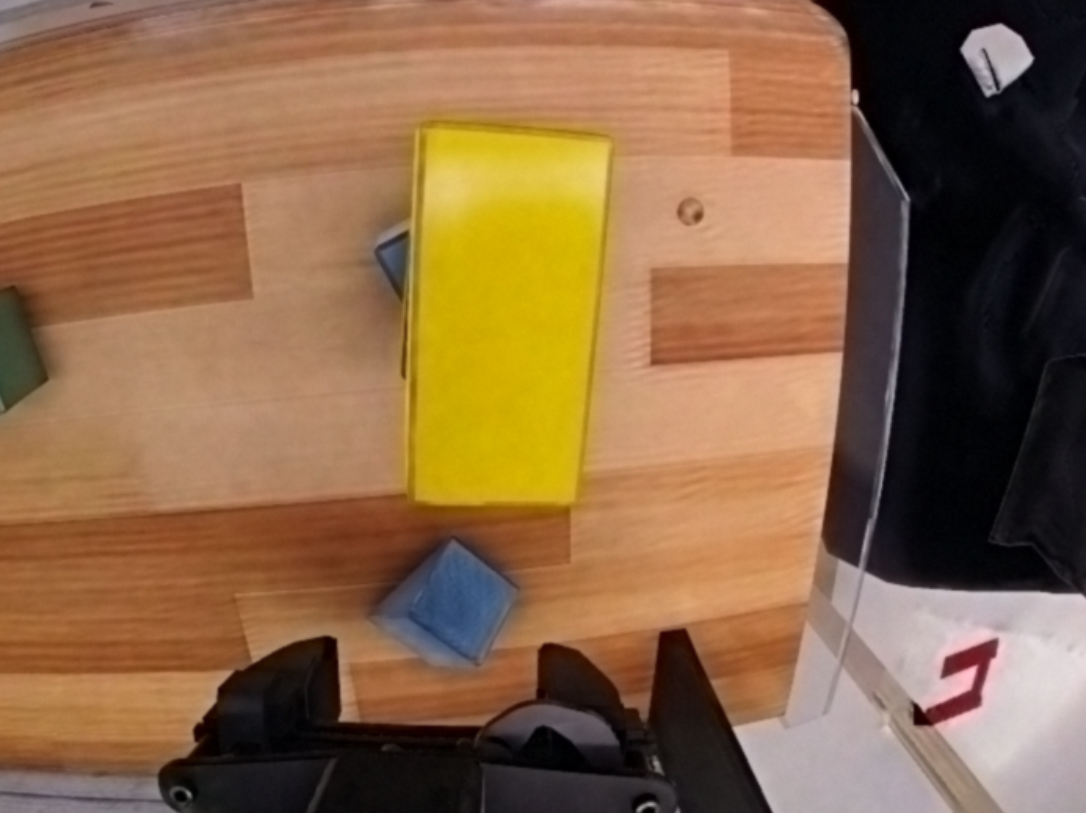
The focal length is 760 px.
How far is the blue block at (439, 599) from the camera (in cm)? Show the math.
Actual size ~ 3.2 cm
Edge pixels: (409, 576), (493, 643)
Size in pixels = sqrt((493 - 409)**2 + (643 - 576)**2) = 107 px
Depth = focal length * actual size / size in pixels = 760 * 3.2 / 107 = 22.7 cm
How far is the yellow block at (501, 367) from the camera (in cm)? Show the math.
Actual size ~ 5.9 cm
Edge pixels: (494, 505), (515, 125)
Size in pixels = sqrt((515 - 494)**2 + (505 - 125)**2) = 381 px
Depth = focal length * actual size / size in pixels = 760 * 5.9 / 381 = 11.8 cm
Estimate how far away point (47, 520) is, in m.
0.20
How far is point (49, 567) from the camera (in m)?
0.21
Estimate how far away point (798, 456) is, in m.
0.23
